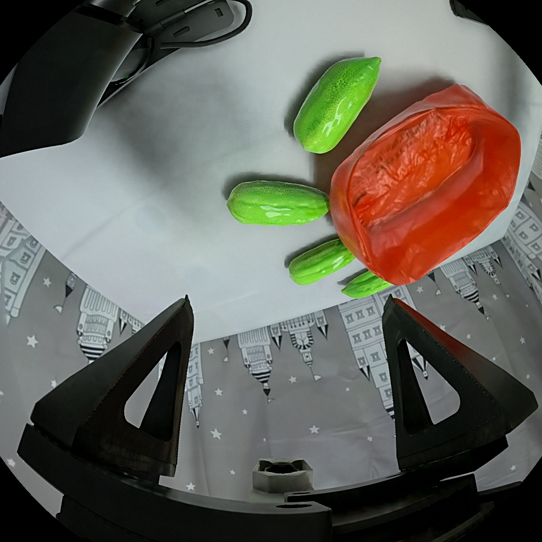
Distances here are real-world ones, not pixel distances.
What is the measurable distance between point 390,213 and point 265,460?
0.353 meters

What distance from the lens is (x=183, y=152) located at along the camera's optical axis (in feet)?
0.684

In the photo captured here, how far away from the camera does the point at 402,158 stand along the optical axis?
0.240 meters

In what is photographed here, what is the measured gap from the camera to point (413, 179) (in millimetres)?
266

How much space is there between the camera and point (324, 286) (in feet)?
1.460

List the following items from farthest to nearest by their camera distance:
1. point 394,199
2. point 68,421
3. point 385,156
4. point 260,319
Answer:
1. point 260,319
2. point 394,199
3. point 385,156
4. point 68,421

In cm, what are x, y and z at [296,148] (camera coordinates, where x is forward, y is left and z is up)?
(22.6, -2.8, 13.6)

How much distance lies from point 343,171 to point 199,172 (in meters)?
0.156

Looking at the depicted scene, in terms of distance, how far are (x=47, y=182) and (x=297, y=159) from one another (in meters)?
0.329

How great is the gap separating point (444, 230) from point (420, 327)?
299 mm

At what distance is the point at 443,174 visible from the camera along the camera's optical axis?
0.259 meters

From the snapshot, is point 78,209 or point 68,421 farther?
point 78,209

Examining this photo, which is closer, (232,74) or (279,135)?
(232,74)

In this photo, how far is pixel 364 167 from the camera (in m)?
0.249

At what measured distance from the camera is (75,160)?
0.568 ft

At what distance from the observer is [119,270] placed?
32.4 cm

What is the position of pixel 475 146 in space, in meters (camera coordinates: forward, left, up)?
(0.212, -0.323, 0.197)
